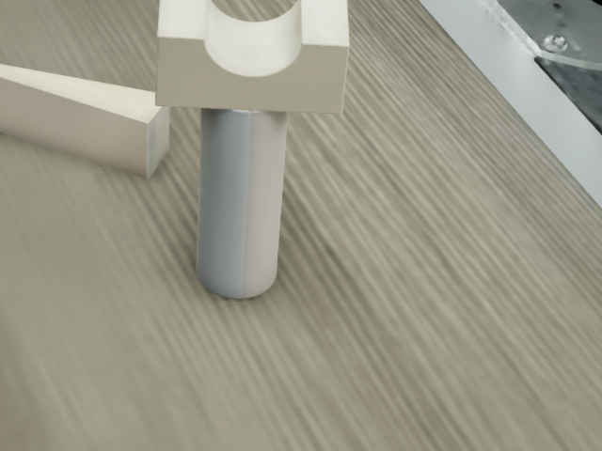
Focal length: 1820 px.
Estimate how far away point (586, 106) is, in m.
0.77
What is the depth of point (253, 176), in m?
0.62
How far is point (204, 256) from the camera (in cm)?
65.4
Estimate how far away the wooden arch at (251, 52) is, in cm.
58.4
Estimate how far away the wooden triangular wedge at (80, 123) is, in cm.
74.2
